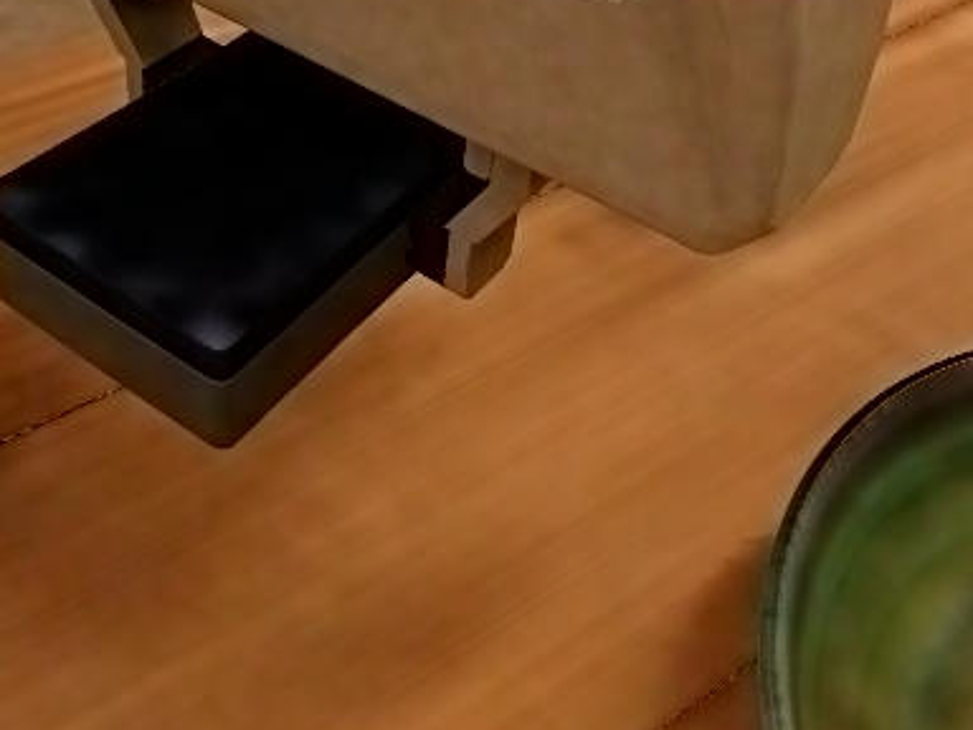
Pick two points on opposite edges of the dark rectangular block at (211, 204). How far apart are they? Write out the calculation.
Real span ≈ 6.5 cm
Edges: (96, 124), (369, 315)
Apparent span = √((369 - 96)² + (315 - 124)²) = 333 px
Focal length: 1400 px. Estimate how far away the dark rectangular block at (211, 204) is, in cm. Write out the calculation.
Depth = focal length × real span / apparent span = 1400 × 6.5 / 333 = 27.3 cm
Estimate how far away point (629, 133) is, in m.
0.214
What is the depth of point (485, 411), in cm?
36.2
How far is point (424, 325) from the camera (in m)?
0.384
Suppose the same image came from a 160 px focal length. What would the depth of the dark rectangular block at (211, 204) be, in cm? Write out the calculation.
Depth = focal length × real span / apparent span = 160 × 6.5 / 333 = 3.1 cm
